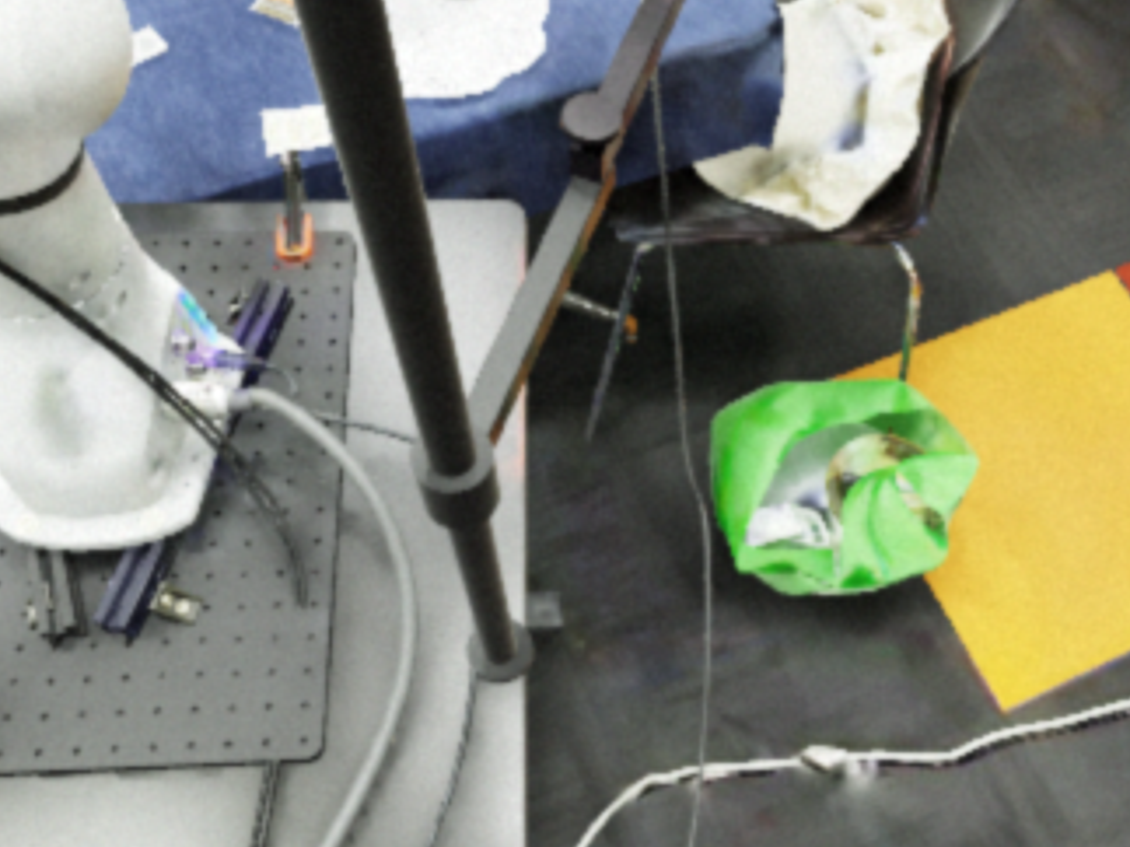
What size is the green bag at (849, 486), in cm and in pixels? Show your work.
Actual span ≈ 35.4 cm
Edges: (710, 486), (968, 486)
Span in the image = 968 - 710 = 258 px
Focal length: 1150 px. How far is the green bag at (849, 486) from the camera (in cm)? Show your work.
Distance = focal length * actual span / span in the image = 1150 * 35.4 / 258 = 157.8 cm
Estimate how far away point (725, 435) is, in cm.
161.4
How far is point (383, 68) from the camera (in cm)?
33.5
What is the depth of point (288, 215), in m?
0.971
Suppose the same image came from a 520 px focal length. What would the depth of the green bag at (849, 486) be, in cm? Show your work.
Distance = focal length * actual span / span in the image = 520 * 35.4 / 258 = 71.3 cm
